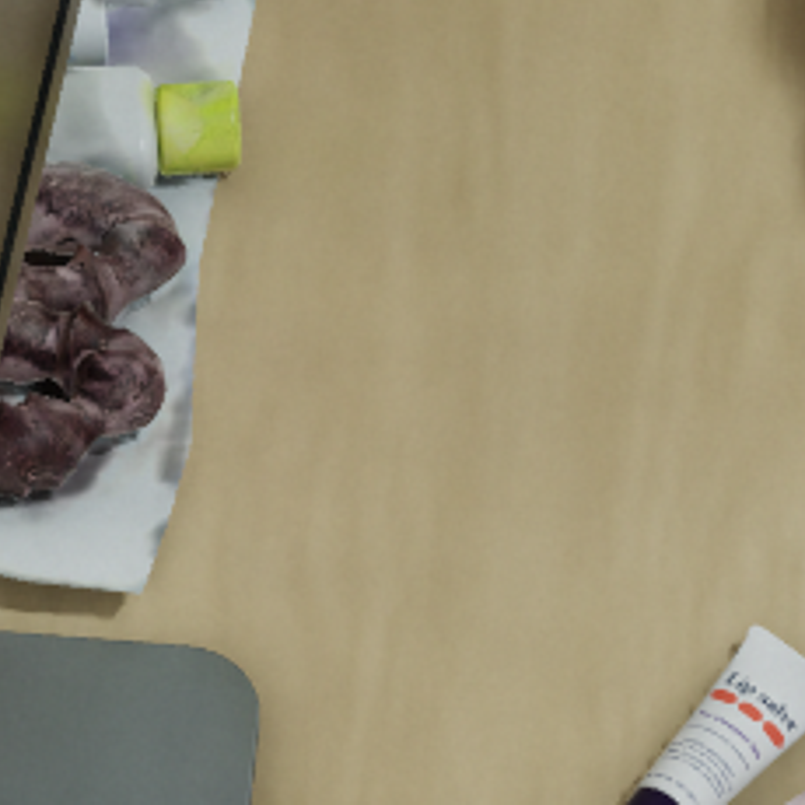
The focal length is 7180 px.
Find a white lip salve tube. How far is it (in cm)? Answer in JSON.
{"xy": [736, 719], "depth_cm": 174.2}
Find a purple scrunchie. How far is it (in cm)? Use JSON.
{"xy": [12, 446], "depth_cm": 178.1}
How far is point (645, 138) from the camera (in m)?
1.878
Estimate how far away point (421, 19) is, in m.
1.904
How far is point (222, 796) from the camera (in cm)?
173.4
